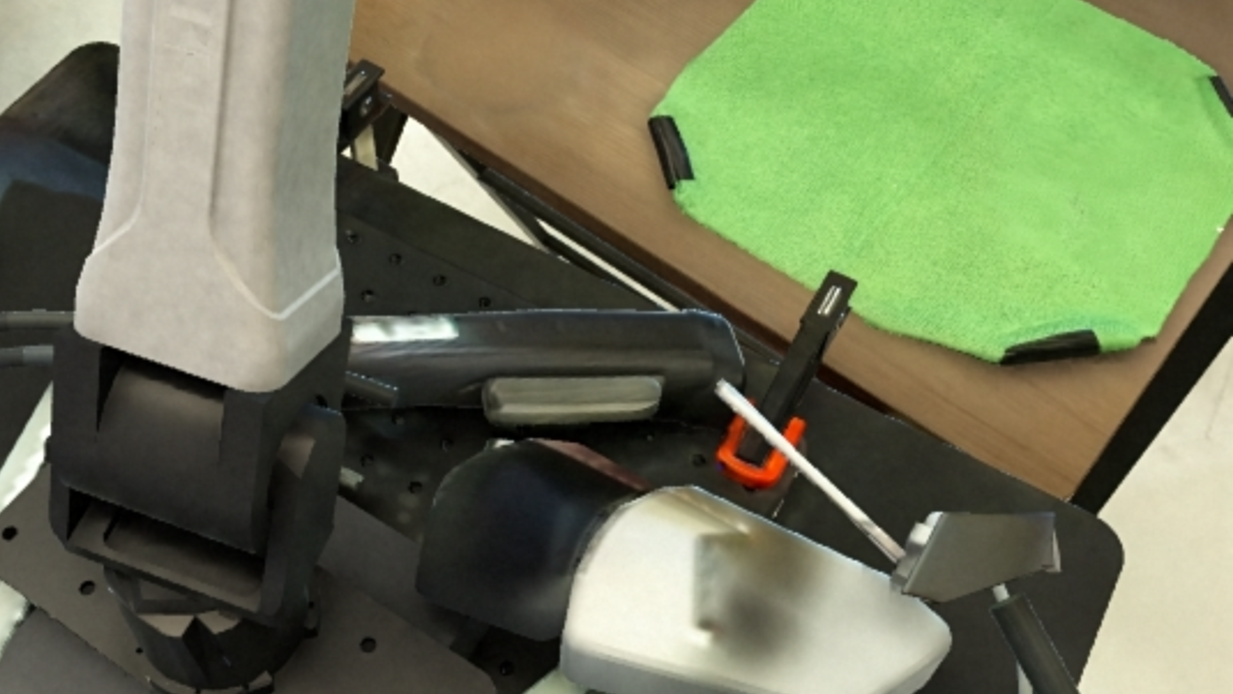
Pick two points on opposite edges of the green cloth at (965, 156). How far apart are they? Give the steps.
Real size ~ 29.5 cm
Opposite edges: (721, 34), (1195, 271)
Size in pixels = sqrt((1195 - 721)**2 + (271 - 34)**2) = 530 px
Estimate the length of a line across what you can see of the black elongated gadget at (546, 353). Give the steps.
Real size ~ 4.9 cm
Opposite edges: (545, 424), (547, 309)
Size in pixels = sqrt((547 - 545)**2 + (424 - 309)**2) = 115 px
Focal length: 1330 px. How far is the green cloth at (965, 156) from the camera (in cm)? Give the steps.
Distance from the camera = focal length * real size / size in pixels = 1330 * 29.5 / 530 = 74.0 cm
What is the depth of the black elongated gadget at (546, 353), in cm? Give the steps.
Distance from the camera = focal length * real size / size in pixels = 1330 * 4.9 / 115 = 56.7 cm
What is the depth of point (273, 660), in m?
0.465
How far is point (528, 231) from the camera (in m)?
1.500
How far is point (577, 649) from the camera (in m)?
0.461
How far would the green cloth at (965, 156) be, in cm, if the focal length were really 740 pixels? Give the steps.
Distance from the camera = focal length * real size / size in pixels = 740 * 29.5 / 530 = 41.2 cm
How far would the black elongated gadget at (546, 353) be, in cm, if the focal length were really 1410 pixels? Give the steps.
Distance from the camera = focal length * real size / size in pixels = 1410 * 4.9 / 115 = 60.1 cm
